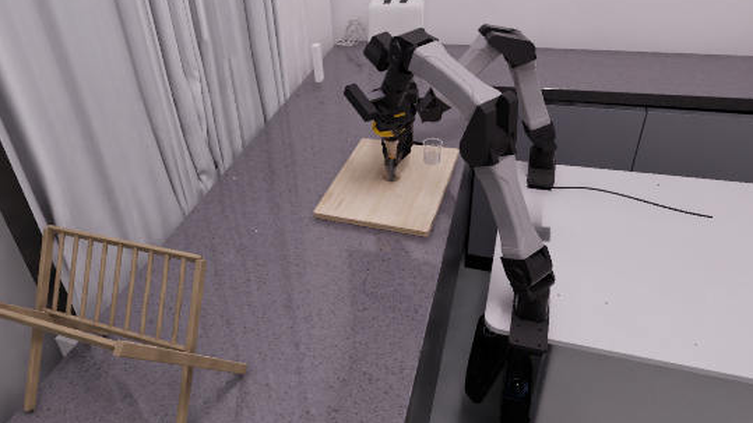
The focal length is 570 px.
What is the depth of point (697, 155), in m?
1.77
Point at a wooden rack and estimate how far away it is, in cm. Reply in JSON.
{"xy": [53, 325], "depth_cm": 71.0}
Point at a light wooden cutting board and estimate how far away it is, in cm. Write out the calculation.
Position in the image: (382, 201)
Edges: (338, 174), (444, 193)
Apparent span = √((444 - 338)² + (193 - 174)²) = 108 px
Actual span ≈ 27.6 cm
Depth = focal length × actual span / apparent span = 570 × 27.6 / 108 = 145.7 cm
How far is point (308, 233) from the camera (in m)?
1.31
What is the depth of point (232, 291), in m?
1.18
